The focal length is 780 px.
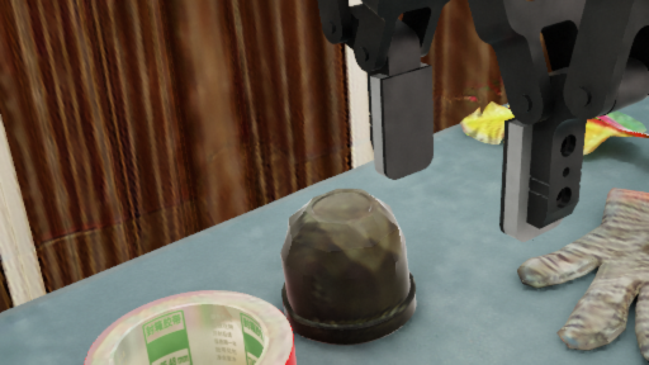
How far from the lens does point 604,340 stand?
43.2 cm

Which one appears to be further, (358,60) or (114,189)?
(114,189)

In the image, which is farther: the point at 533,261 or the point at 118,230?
the point at 118,230

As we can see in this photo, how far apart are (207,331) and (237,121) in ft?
1.861

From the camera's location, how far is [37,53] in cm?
97.1

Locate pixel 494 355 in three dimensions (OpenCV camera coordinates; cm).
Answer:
(9.5, 9.6, 43.2)

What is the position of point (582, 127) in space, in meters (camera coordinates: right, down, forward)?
(0.071, -0.015, 0.216)

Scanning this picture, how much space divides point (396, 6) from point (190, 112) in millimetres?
756

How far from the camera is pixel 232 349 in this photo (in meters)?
0.432

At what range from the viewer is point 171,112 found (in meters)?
0.978

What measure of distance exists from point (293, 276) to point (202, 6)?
0.545 m

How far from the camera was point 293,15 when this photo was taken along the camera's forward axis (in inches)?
35.67

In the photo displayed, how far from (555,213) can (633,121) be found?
0.492 metres

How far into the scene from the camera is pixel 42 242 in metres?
1.093

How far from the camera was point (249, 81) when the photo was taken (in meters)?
0.946

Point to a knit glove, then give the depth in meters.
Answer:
[612,245], 0.515 meters

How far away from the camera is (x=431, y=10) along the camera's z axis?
0.835ft

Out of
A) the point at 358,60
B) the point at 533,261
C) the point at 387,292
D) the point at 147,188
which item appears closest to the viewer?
the point at 358,60
